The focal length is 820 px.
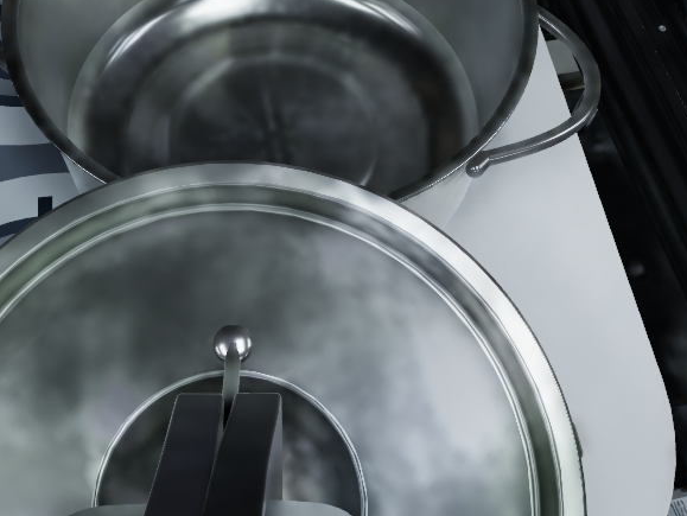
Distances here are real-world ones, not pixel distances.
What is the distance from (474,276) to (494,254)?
81 mm

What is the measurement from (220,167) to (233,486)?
0.063 meters

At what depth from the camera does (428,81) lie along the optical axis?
0.804 ft

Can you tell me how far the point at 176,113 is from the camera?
0.772 feet

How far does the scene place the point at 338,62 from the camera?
248 millimetres

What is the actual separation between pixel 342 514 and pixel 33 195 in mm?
157

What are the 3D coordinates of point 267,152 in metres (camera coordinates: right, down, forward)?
(-0.021, -0.030, 0.230)

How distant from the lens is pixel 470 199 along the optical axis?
23.1 cm

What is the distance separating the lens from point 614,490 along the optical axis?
197 millimetres

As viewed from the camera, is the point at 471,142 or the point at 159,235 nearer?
the point at 159,235

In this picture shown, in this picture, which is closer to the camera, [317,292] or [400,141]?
[317,292]

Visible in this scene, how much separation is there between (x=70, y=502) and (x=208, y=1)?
0.168 m

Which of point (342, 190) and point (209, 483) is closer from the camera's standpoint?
point (209, 483)

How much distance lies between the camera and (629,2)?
1.057 feet

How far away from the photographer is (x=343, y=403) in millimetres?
139

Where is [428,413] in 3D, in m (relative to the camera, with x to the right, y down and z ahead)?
(0.015, 0.027, 0.143)

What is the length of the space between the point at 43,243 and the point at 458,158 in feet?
0.271

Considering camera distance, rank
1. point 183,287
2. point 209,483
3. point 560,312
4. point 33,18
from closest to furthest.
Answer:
point 209,483, point 183,287, point 33,18, point 560,312

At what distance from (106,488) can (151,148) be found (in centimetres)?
12.0

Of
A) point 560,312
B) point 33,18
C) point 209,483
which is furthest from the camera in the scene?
point 560,312

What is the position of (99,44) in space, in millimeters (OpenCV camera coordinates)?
(-70, -61, 232)

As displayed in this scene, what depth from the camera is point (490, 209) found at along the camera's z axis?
23.0 cm

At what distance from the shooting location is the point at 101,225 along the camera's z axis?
145 mm
